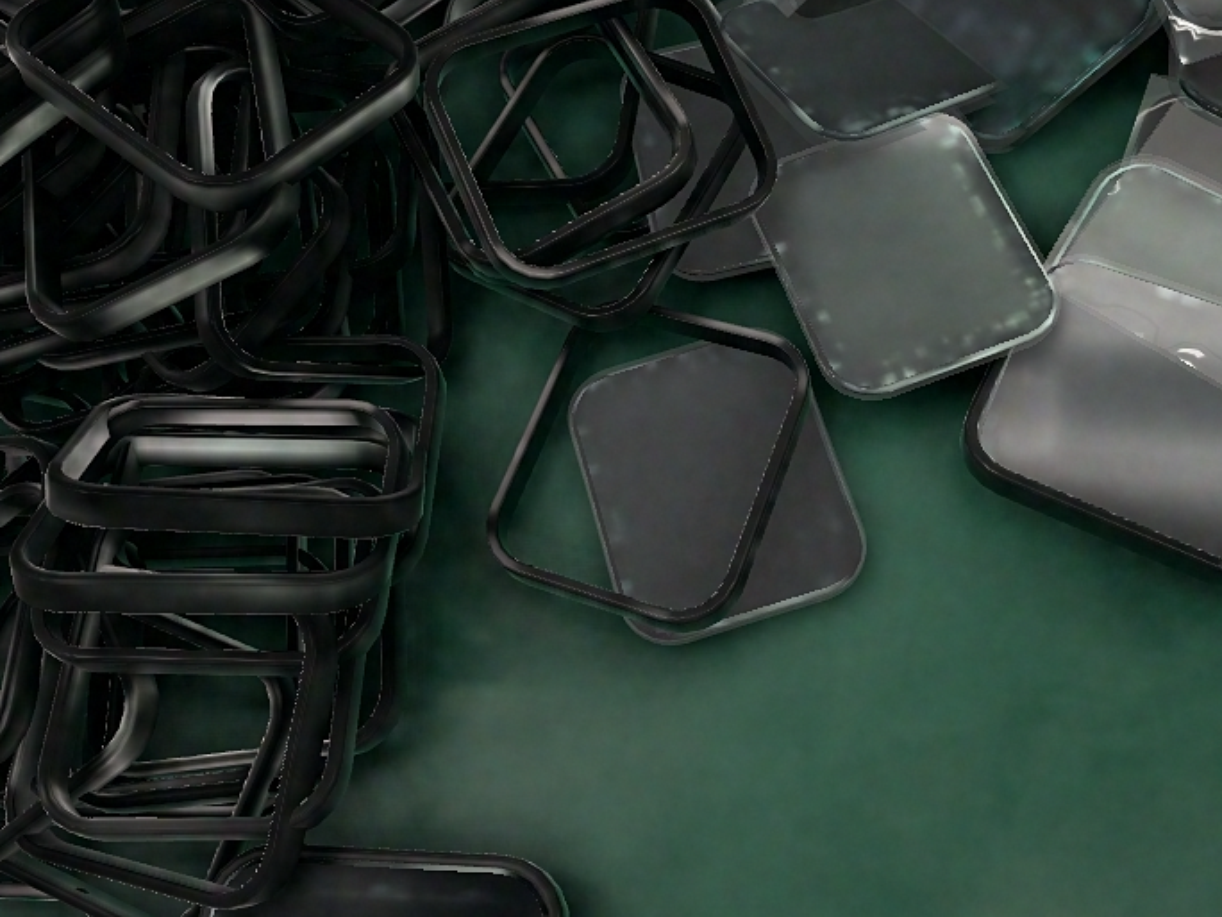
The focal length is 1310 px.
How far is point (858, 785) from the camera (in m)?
0.165
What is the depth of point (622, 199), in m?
0.178
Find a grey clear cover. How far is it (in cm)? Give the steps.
Location: (913, 236)
Endpoints: (791, 304), (1012, 203)
Apparent size = √((1012 - 791)² + (304 - 203)²) = 243 px
Real size ≈ 3.5 cm
Depth = focal length × real size / apparent size = 1310 × 3.5 / 243 = 18.9 cm
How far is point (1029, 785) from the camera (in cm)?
16.3
